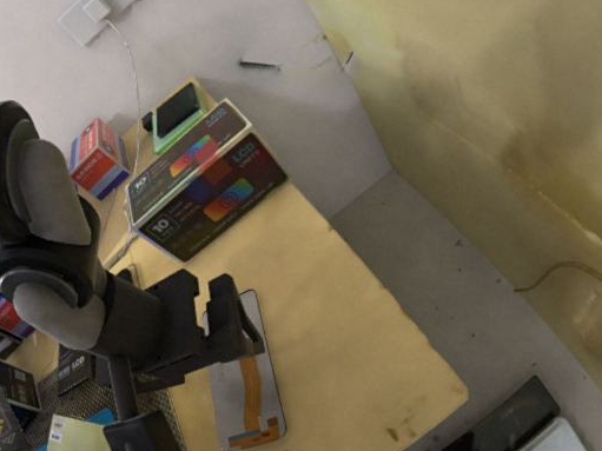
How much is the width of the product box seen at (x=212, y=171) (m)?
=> 0.129 m
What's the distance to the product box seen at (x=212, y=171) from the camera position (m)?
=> 0.402 m
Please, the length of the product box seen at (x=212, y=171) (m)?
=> 0.181 m
